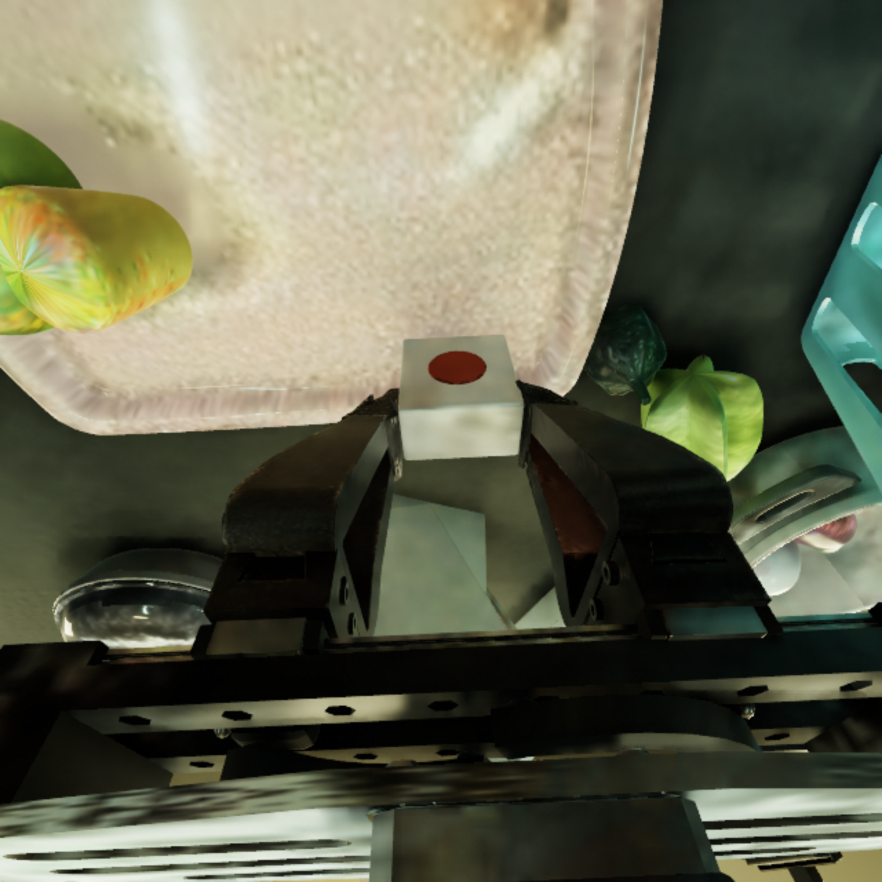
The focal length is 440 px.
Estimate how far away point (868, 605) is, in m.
0.24
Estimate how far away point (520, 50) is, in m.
0.12
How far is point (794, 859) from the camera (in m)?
0.53
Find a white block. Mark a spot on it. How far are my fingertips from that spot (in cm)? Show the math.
Where the fingertips would meet: pixel (457, 399), depth ~ 14.3 cm
White block: pixel (473, 408), depth ~ 12.1 cm
Ahead = object depth - fingertip depth = 12.1 - 14.3 = -2.2 cm
Right of the fingertips ~ 0.4 cm
Down from the fingertips ~ 0.4 cm
Distance = sqrt(ahead**2 + right**2 + down**2) = sqrt((-2.2)**2 + 0.4**2 + 0.4**2) = 2.3 cm
